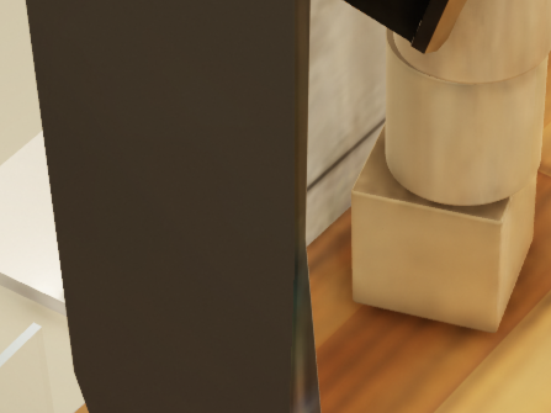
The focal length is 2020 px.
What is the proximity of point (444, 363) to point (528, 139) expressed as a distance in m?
0.047

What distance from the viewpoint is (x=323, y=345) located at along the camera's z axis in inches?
15.28

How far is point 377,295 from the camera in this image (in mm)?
392

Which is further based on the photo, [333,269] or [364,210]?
[333,269]

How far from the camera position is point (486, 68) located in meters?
0.347

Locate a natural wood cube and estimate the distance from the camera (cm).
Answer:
[427,237], 37.7 cm

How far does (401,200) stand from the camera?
0.374m

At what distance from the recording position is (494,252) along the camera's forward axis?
1.227 ft

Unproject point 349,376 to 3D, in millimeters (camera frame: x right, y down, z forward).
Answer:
(14, 32, 382)

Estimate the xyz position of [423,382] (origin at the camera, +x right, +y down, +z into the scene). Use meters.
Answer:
(0.028, 0.033, 0.380)

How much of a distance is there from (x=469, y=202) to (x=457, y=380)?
0.114 feet

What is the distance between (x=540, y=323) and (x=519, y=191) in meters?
0.028

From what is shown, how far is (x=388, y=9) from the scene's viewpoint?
322 millimetres

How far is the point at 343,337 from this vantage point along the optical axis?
390 millimetres

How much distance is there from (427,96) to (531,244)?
6.2 centimetres

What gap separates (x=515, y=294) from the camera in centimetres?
39.7
